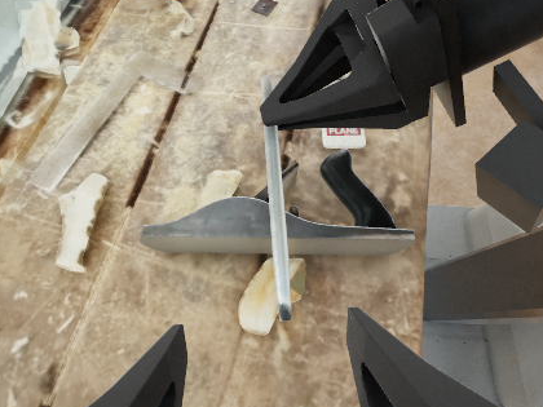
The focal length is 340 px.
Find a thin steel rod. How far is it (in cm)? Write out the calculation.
Location: (273, 142)
Opposite edges: (271, 126), (285, 321)
Apparent span = sqrt((285 - 271)^2 + (321 - 126)^2) = 196 px
True span: about 10.5 cm
Distance = focal length * true span / apparent span = 340 * 10.5 / 196 = 18.2 cm
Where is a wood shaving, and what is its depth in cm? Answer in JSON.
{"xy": [42, 23], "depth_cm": 43.4}
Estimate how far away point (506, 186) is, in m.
0.116
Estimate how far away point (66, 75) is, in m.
0.432
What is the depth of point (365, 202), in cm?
28.4
